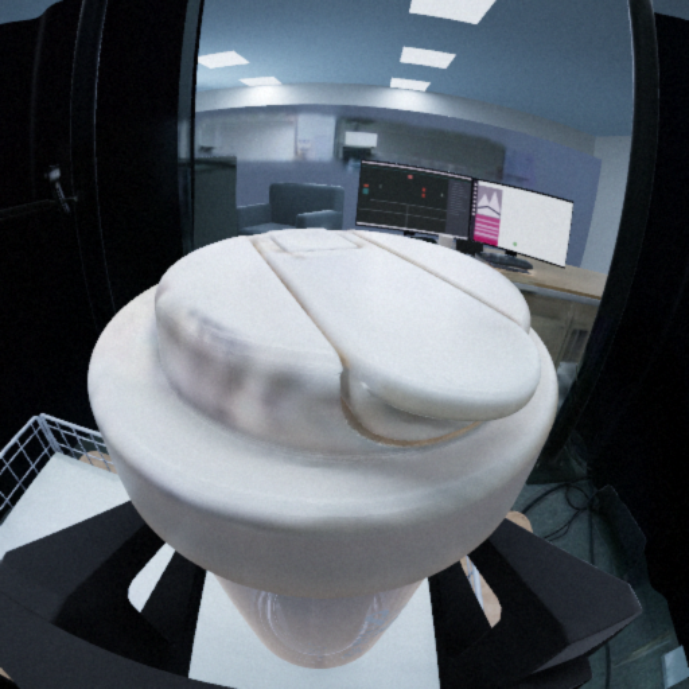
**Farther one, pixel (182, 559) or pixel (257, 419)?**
Pixel (182, 559)

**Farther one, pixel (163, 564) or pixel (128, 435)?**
Pixel (163, 564)

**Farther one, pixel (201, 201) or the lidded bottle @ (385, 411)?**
Pixel (201, 201)

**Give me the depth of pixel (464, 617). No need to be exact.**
7 centimetres

